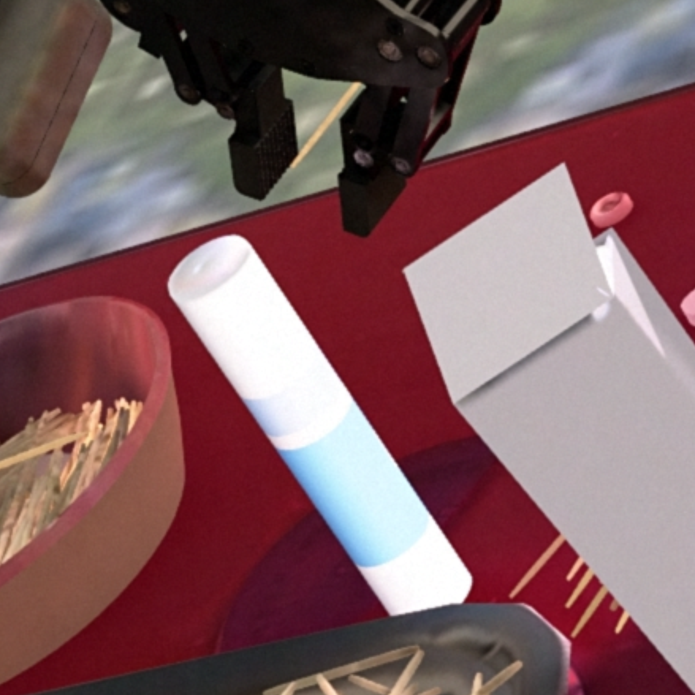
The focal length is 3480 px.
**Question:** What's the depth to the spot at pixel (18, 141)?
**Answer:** Around 25.8 in

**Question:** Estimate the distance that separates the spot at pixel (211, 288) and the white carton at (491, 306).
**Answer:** Around 3.6 in

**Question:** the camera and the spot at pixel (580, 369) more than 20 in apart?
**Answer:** Yes

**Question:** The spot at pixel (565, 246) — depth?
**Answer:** Around 27.4 in

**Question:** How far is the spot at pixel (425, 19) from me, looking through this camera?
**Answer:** Around 30.5 in

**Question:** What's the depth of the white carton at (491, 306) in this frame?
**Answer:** Around 27.4 in

